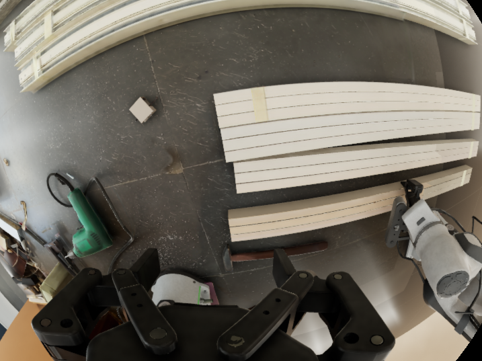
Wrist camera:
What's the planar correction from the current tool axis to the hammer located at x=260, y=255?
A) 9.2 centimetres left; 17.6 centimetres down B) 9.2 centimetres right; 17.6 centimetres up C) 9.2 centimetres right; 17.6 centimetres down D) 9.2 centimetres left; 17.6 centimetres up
C
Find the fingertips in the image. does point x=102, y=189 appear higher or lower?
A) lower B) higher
B
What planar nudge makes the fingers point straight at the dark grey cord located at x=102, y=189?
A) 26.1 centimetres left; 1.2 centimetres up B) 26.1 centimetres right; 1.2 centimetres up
A
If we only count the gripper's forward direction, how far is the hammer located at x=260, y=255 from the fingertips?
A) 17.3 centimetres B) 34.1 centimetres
B
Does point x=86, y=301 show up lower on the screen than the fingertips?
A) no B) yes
B
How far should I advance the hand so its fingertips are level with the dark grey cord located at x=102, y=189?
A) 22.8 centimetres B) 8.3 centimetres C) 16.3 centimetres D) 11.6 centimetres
A
